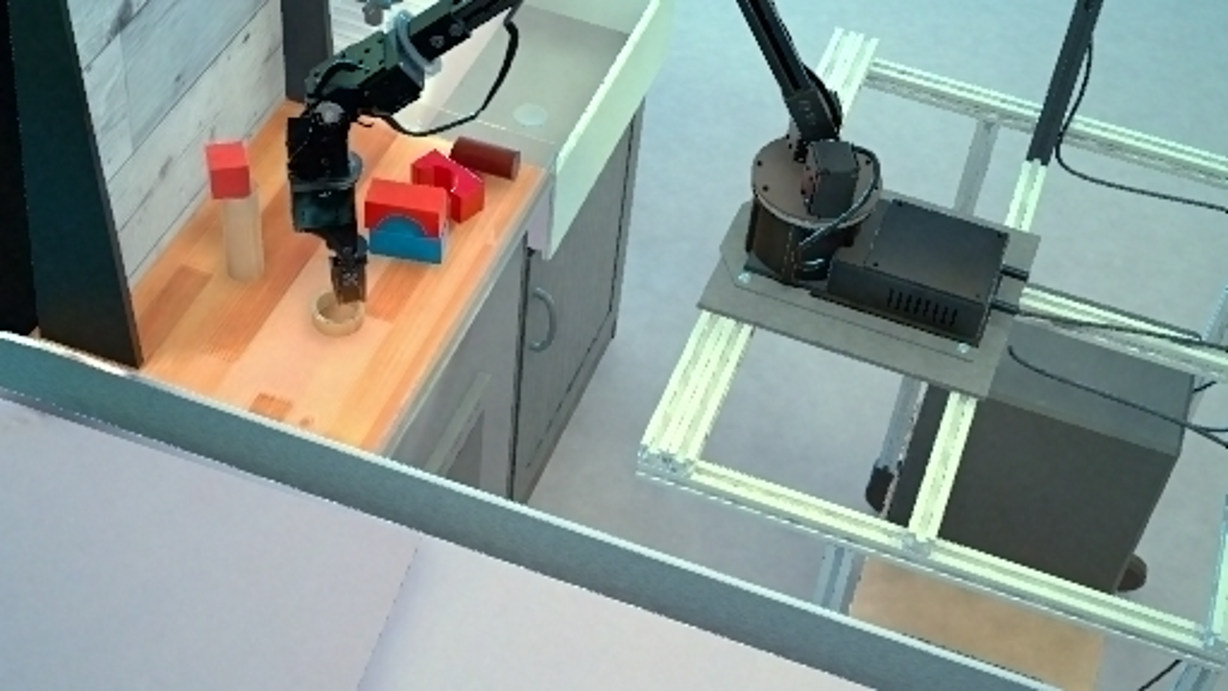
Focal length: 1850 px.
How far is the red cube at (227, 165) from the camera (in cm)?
138.8
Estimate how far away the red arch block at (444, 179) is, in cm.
153.0
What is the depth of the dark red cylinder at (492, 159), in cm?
154.2
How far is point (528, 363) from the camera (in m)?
1.794
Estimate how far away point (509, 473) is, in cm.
188.0
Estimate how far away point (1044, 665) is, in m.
1.722
